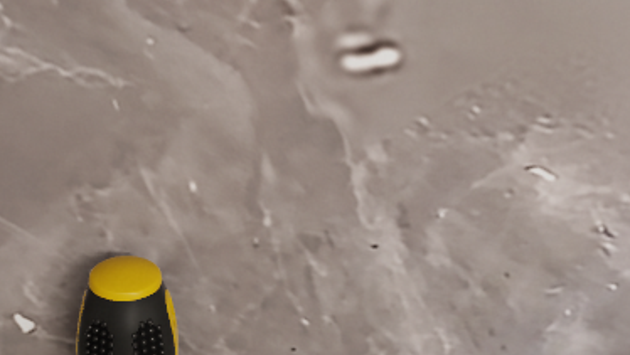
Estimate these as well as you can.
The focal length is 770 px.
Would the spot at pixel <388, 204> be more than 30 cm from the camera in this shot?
No.
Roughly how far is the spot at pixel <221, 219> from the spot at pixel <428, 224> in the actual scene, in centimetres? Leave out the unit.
5.4
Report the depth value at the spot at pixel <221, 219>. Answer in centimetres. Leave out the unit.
19.5
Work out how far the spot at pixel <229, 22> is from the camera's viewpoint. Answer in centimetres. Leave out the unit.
17.7
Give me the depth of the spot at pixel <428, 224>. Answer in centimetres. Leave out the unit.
20.4
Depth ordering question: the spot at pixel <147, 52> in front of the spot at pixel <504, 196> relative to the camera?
Yes.
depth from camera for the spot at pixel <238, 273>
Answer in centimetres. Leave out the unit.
20.1
